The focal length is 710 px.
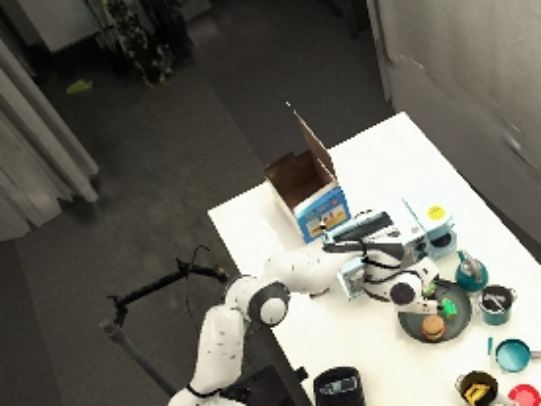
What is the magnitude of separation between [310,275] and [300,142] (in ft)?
7.72

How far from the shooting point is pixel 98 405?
3.43 metres

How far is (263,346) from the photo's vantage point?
337.5 centimetres

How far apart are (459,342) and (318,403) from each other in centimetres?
50.0

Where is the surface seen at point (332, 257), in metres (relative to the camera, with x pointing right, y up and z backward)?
(0.166, -0.149, -1.920)

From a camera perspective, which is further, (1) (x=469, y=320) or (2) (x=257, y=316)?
(1) (x=469, y=320)

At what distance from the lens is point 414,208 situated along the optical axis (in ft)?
7.83

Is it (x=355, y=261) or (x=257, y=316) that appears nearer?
(x=257, y=316)

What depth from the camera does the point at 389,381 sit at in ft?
7.34

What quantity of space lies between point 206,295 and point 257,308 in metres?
1.91

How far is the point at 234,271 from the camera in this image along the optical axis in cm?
370.7

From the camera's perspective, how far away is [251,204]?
289.2 centimetres

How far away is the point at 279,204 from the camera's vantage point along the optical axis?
9.337ft

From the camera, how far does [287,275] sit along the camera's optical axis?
1.86 m

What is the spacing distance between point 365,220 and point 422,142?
0.60 meters

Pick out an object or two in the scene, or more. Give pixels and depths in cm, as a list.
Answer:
- cardboard box (296, 173): 282.8 cm
- black pot (465, 387): 212.1 cm
- teal frying pan (518, 352): 216.4 cm

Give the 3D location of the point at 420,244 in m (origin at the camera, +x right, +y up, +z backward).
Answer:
(0.502, -0.137, -2.345)

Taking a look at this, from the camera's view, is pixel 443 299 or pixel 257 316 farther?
pixel 443 299
